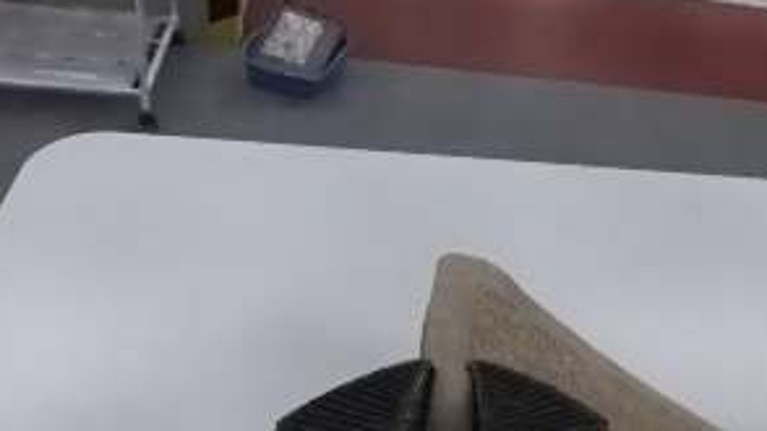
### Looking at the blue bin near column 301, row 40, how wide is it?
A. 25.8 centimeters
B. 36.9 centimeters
A.

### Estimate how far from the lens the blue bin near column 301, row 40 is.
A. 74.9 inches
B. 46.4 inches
A.

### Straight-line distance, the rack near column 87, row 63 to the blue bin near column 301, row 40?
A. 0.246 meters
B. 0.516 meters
B.

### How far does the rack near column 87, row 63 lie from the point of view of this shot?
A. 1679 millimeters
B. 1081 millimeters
A.

